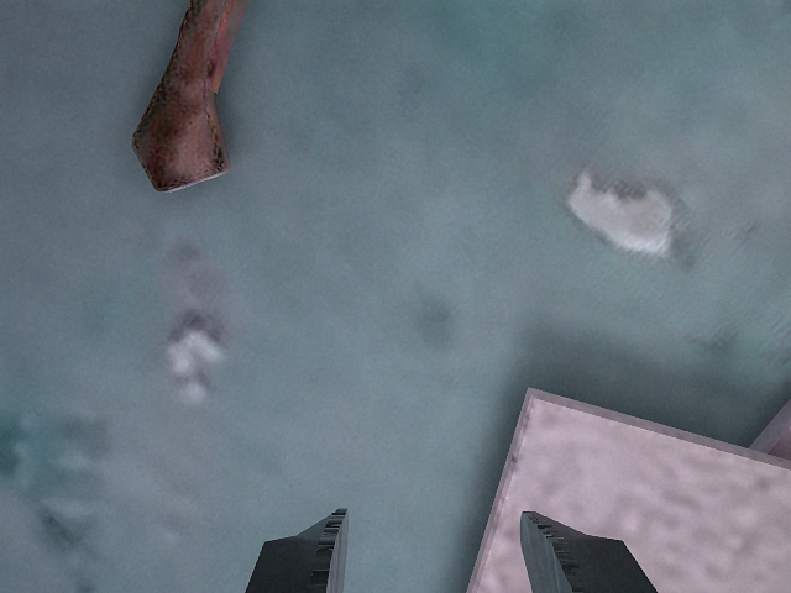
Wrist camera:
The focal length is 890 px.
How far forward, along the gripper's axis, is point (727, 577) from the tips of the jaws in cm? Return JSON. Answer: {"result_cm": 2.2}
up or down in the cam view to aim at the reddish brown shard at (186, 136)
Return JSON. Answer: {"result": "up"}
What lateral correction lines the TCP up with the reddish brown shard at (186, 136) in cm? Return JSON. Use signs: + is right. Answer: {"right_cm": -5.6}
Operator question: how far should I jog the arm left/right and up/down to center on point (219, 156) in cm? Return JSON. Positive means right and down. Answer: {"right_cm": -4.8, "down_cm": -7.7}
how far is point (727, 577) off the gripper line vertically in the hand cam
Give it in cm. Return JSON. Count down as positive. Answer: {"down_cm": 2.1}
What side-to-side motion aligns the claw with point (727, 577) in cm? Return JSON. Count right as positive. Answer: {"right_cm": 7.0}
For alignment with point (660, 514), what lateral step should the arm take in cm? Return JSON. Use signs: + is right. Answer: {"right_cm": 5.4}
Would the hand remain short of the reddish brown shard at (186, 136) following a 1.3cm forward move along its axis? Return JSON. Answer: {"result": true}
